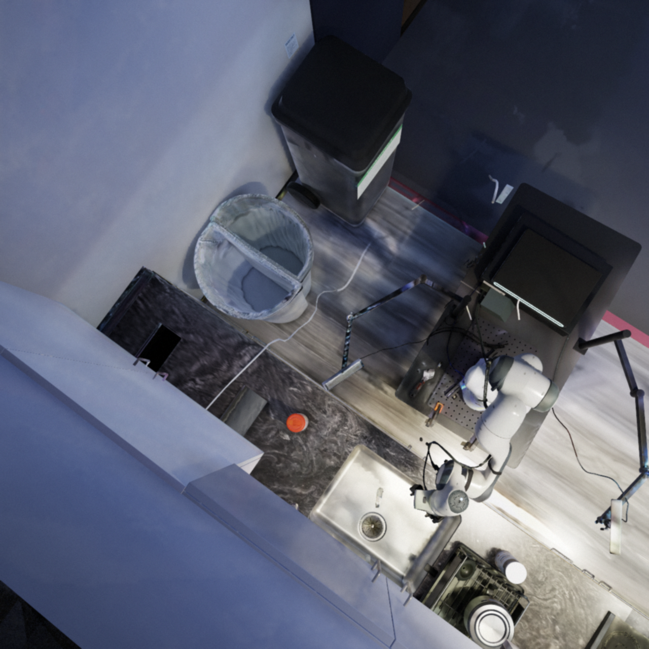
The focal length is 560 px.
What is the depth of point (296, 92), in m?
2.39
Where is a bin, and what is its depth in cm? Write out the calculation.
Position in the image: (252, 212)
Edges: (231, 198), (312, 264)
Span in the image = √((312 - 231)² + (264 - 198)²) = 104 px
True span ≈ 51.5 cm
Distance from the camera = focal length · true span / span in the image = 560 · 51.5 / 104 = 277.3 cm
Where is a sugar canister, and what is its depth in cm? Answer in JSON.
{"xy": [514, 573], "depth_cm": 205.7}
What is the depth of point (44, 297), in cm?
192.0
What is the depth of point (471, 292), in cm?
249.6
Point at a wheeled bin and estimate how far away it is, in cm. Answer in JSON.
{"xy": [363, 126], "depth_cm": 234.6}
